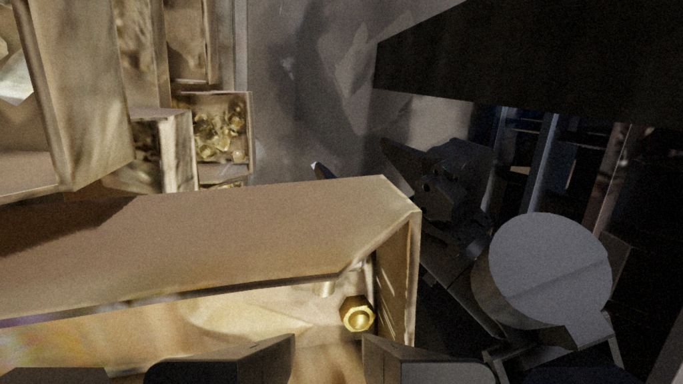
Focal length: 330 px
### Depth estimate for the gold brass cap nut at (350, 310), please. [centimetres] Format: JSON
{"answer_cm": 21.7}

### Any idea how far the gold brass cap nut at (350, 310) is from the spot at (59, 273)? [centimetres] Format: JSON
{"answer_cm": 15.5}

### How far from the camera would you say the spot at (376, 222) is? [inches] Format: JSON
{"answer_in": 5.4}

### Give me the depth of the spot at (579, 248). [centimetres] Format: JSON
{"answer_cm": 16.7}

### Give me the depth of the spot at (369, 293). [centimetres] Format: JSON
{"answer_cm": 22.9}

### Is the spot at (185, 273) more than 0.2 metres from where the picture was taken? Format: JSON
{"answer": false}

